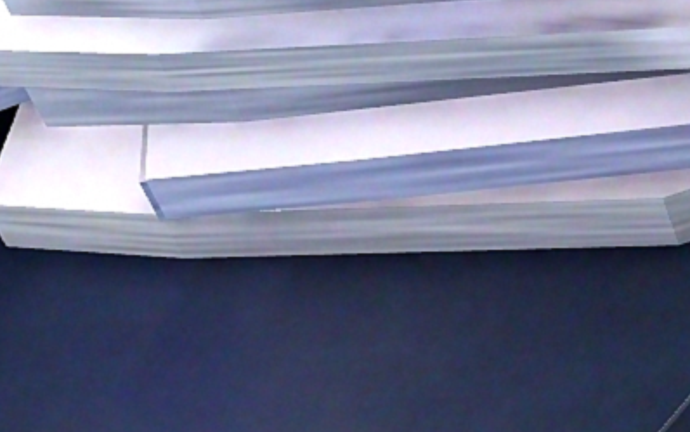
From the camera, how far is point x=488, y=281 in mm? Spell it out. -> Four hundred ninety millimetres
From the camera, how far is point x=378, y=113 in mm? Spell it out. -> Four hundred seventy-seven millimetres
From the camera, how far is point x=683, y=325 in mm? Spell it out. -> Four hundred seventy millimetres
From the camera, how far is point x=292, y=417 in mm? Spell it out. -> Four hundred eighty-three millimetres
